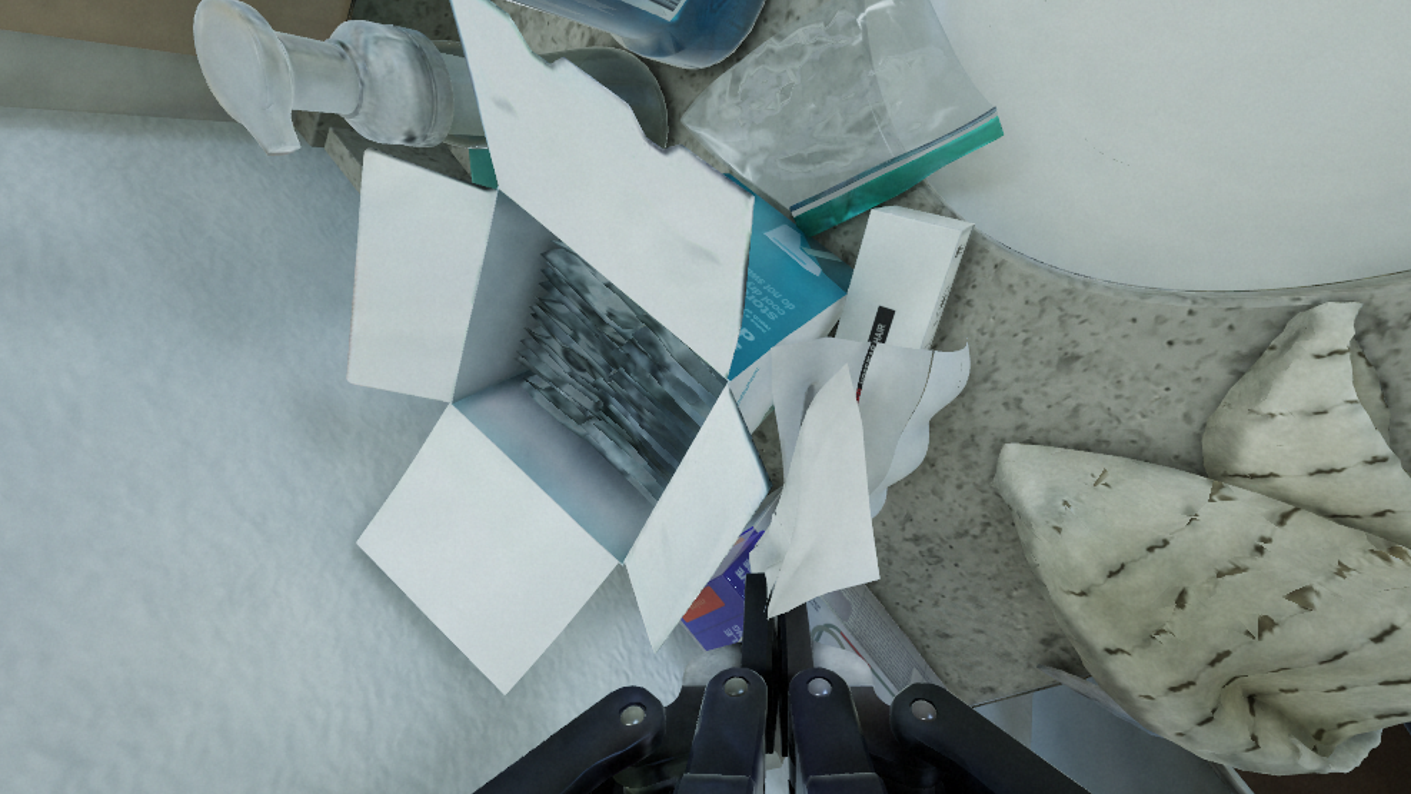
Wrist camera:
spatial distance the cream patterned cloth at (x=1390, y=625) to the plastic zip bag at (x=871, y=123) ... 0.281 m
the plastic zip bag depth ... 0.264 m
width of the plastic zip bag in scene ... 0.120 m
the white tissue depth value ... 0.118 m
